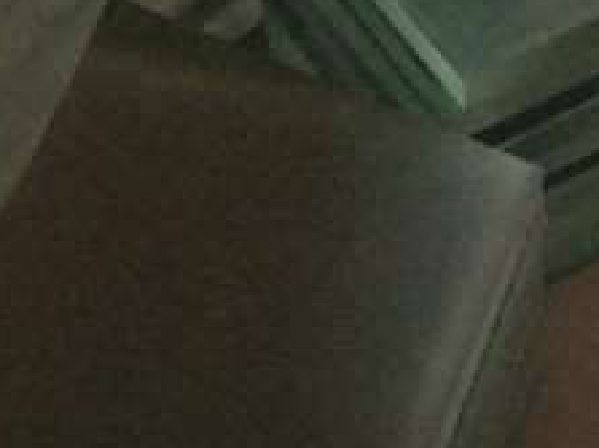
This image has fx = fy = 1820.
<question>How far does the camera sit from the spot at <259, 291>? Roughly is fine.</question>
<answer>Around 13 cm.</answer>
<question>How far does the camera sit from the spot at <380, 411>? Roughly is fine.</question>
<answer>Around 12 cm.</answer>
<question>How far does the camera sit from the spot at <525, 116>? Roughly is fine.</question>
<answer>Around 14 cm.</answer>
